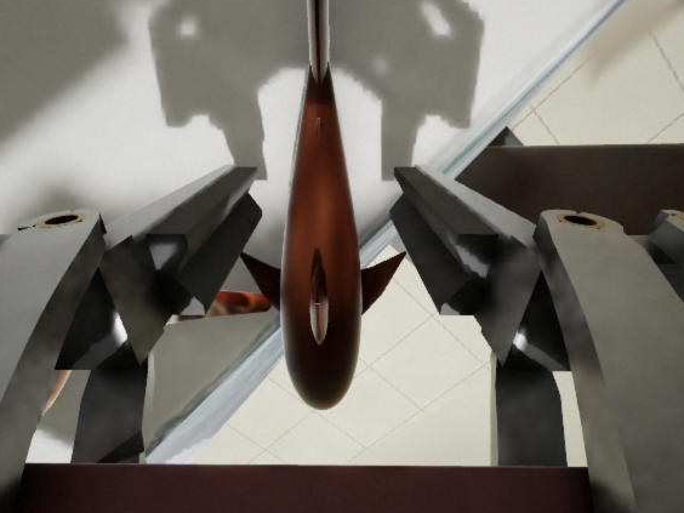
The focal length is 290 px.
The distance between the lens and the dark brown wooden shark seen at (330, 295) is 11.1cm.
The picture puts the spot at pixel (537, 214) at a depth of 33.4cm.
From the viewpoint, the spot at pixel (332, 155) is farther than the spot at pixel (318, 492) by approximately 8.3cm.
The spot at pixel (657, 292) sits 2.9cm from the camera.
